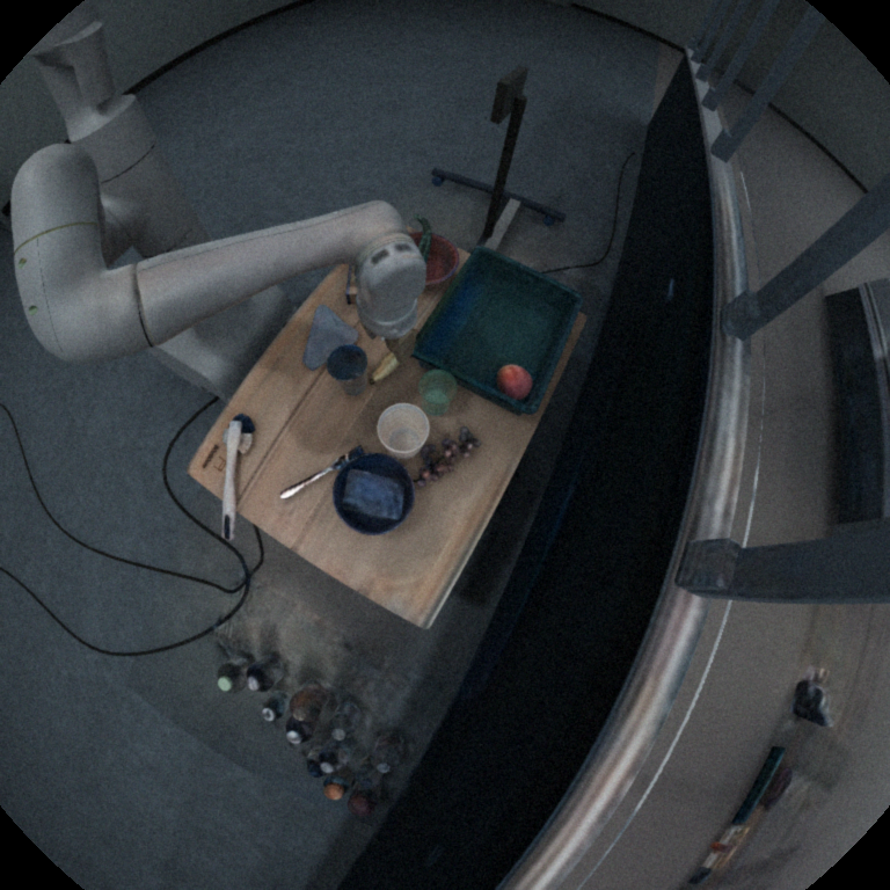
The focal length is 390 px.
What length does the blue sponge have? 102 millimetres.
What's the blue sponge's width? 72 millimetres.
Compare the blue sponge with the green tray: which one is closer to the camera? The blue sponge.
